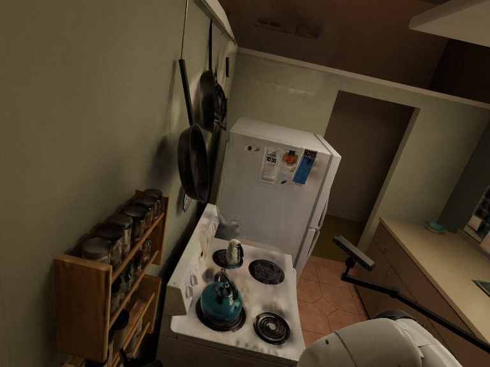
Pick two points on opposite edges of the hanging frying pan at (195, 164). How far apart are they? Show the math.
Real size ≈ 42.6 cm
Edges: (181, 59), (197, 200)
Apparent size = √((197 - 181)² + (200 - 59)²) = 142 px
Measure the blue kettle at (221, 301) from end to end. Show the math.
Real size ≈ 19.7 cm
Edges: (210, 283), (233, 320)
Apparent size = √((233 - 210)² + (320 - 283)²) = 44 px
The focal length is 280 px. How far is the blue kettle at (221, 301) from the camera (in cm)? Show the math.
Depth = focal length · real size / apparent size = 280 · 19.7 / 44 = 125.4 cm
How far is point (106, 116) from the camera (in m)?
0.532
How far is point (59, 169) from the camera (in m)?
0.434
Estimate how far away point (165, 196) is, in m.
0.761
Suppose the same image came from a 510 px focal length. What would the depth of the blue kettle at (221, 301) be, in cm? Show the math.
Depth = focal length · real size / apparent size = 510 · 19.7 / 44 = 228.3 cm
